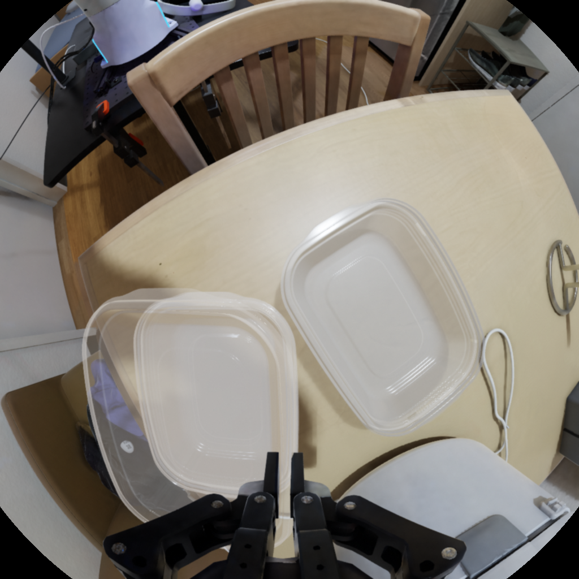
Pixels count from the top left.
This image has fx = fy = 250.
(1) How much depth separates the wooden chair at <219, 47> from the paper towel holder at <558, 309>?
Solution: 0.046 m.
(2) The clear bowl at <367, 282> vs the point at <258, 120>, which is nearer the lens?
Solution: The clear bowl at <367, 282>.
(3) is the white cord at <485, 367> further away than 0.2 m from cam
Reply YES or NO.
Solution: YES.
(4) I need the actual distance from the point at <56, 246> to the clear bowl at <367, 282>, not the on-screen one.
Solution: 1.729 m.
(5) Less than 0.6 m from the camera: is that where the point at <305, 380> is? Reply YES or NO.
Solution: YES.
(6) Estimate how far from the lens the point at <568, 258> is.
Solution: 0.256 m.
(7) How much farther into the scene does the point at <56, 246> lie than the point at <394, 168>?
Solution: 0.778 m.
